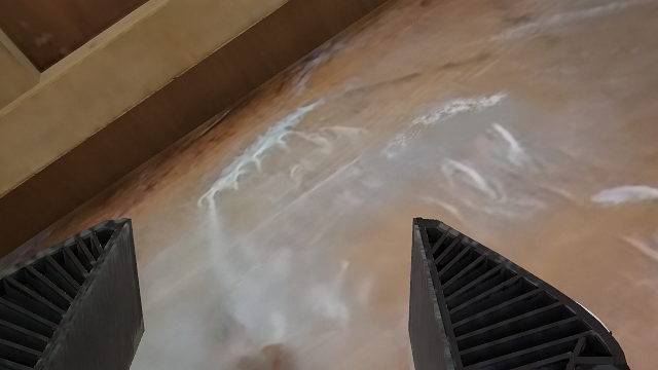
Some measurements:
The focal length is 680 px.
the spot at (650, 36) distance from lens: 335 millimeters
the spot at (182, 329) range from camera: 343 millimeters
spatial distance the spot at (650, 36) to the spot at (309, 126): 190 millimeters
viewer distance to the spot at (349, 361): 286 millimeters
